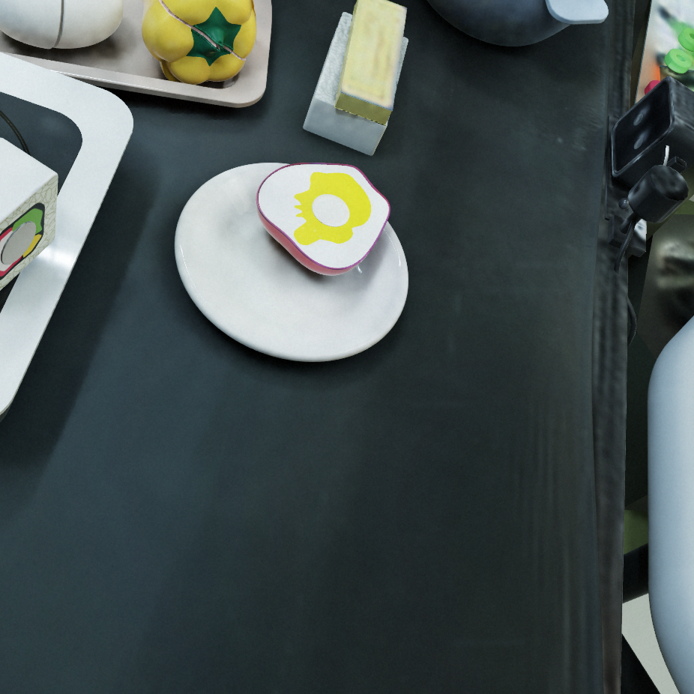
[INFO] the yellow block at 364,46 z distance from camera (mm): 396
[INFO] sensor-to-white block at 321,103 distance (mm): 384
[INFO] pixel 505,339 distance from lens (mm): 375
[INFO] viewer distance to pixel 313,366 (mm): 335
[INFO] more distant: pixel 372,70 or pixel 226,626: pixel 372,70
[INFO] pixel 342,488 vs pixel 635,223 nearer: pixel 342,488
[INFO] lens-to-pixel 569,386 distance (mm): 373
